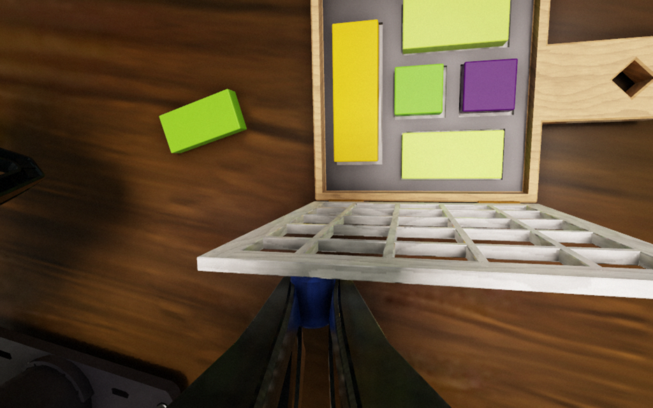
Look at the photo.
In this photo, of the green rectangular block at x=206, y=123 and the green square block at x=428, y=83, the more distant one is the green rectangular block.
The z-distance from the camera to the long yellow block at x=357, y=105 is 21.1 cm.
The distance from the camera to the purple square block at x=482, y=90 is 19.4 cm.
